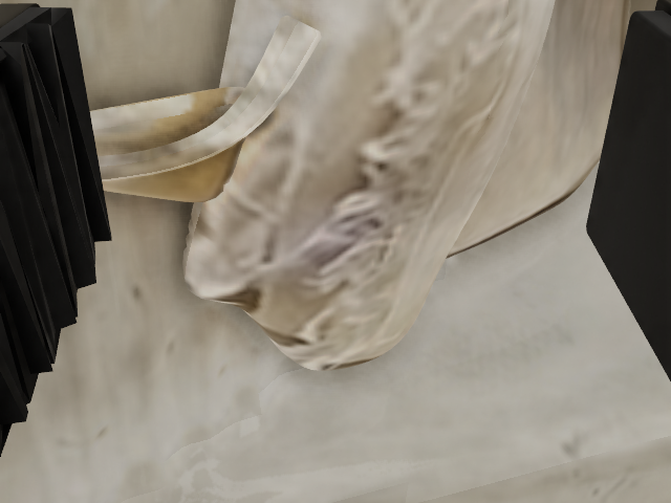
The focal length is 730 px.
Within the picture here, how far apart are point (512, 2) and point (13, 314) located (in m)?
0.106

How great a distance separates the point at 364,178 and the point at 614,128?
0.067 metres

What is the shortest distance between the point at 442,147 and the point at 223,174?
44mm

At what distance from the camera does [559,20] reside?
0.232 meters

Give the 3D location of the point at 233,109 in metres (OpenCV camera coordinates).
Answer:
(-0.017, -0.024, 0.124)

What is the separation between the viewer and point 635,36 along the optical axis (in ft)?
0.244

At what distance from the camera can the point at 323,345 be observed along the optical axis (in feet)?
0.605

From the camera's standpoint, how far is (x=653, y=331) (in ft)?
0.232

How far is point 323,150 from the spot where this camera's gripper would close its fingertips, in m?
0.052

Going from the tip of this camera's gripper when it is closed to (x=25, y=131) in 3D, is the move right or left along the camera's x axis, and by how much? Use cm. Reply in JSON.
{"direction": "left", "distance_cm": 2.9}

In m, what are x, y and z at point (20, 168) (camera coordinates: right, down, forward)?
(-0.028, -0.007, 0.065)

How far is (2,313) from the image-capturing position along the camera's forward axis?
61 millimetres

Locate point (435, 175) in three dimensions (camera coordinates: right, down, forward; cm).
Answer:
(2.1, -1.6, 15.1)

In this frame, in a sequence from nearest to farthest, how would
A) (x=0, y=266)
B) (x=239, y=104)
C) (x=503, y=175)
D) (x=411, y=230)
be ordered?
(x=0, y=266) < (x=239, y=104) < (x=411, y=230) < (x=503, y=175)

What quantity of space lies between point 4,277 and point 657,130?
6.1cm

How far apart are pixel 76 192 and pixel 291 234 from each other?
0.074m

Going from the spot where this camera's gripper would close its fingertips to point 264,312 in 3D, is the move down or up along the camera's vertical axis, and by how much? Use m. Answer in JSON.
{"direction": "down", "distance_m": 0.028}

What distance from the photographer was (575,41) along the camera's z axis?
24.6cm

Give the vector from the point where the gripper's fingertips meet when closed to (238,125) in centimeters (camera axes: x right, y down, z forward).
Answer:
(-1.8, -0.8, 4.1)

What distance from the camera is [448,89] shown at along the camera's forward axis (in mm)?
134

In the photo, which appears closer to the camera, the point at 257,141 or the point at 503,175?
the point at 257,141

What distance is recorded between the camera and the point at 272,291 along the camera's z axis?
163 mm

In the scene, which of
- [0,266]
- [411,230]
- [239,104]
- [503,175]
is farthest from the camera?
[503,175]

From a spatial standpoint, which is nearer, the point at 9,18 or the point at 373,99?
the point at 9,18

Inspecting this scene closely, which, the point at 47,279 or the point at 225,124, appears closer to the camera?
the point at 47,279

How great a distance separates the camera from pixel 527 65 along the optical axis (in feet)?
0.502
